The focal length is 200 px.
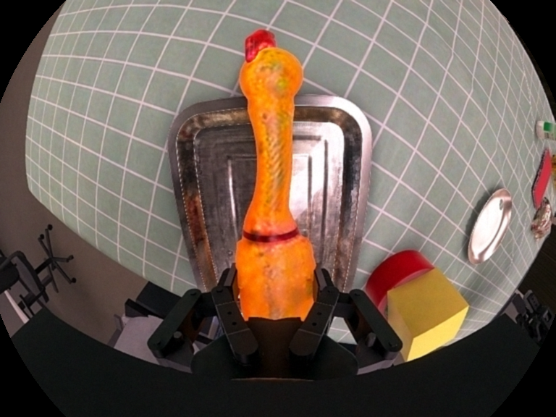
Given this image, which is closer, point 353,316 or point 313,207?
point 353,316

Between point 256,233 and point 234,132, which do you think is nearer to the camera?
point 256,233

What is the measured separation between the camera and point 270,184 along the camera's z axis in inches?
5.33

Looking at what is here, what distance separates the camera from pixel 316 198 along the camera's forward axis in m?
0.20

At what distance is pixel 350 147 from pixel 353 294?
0.13m

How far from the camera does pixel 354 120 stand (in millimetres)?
159

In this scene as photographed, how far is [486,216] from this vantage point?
0.683 ft

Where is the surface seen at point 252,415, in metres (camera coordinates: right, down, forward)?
(-0.003, 0.021, 0.013)

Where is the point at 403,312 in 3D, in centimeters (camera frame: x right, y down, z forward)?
(12.6, 10.4, 16.0)

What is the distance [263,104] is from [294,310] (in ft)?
0.48

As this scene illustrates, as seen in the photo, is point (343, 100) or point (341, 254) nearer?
point (343, 100)

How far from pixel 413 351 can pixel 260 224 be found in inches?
7.97

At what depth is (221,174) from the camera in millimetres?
191

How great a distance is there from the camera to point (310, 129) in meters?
0.18

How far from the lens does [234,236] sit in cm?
21.5

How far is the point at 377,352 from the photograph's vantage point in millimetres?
82

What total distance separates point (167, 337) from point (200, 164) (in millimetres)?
153

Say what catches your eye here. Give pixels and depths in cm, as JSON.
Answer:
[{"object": "yellow cube", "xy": [431, 316], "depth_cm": 13.9}, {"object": "orange rubber chicken", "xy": [264, 72], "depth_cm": 10.1}, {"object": "shallow silver dish", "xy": [485, 234], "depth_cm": 22.1}]
